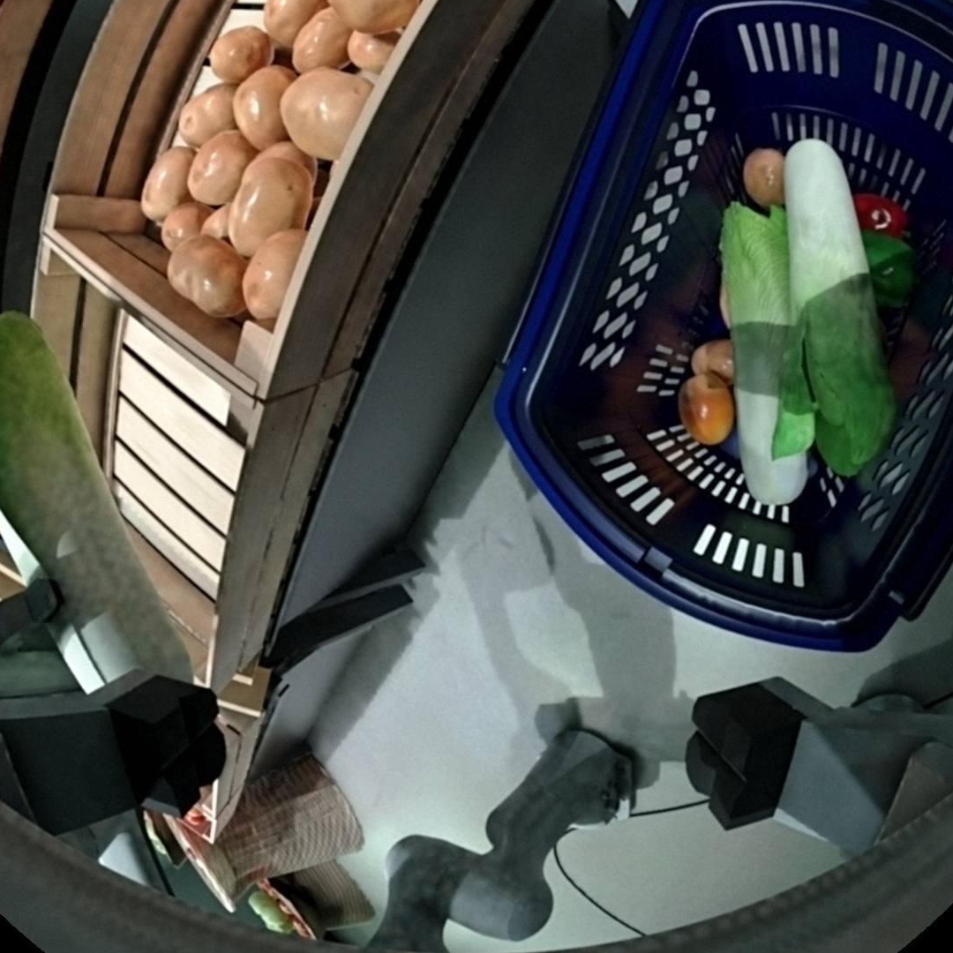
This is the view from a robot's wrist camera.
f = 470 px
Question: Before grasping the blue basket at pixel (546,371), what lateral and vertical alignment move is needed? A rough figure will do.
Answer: right: 6cm, up: 11cm

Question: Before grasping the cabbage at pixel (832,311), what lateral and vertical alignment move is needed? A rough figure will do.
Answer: right: 29cm, up: 16cm

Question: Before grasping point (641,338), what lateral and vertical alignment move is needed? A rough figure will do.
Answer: right: 16cm, up: 16cm

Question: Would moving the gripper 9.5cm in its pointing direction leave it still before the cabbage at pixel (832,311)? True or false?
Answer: true

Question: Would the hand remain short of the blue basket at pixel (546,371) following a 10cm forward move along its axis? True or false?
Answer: true

